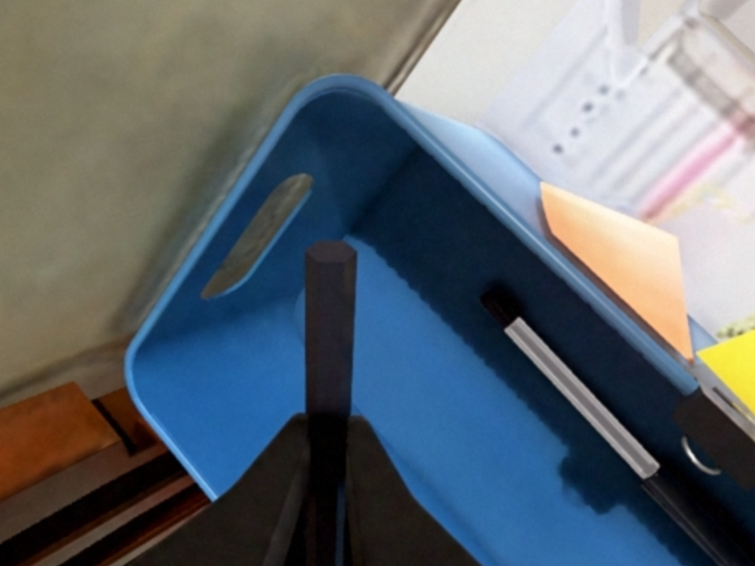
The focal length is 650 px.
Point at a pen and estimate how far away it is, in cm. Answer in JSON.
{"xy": [528, 346], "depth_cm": 25.9}
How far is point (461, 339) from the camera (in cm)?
28.3
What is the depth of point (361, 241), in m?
0.296
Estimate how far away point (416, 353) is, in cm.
29.6
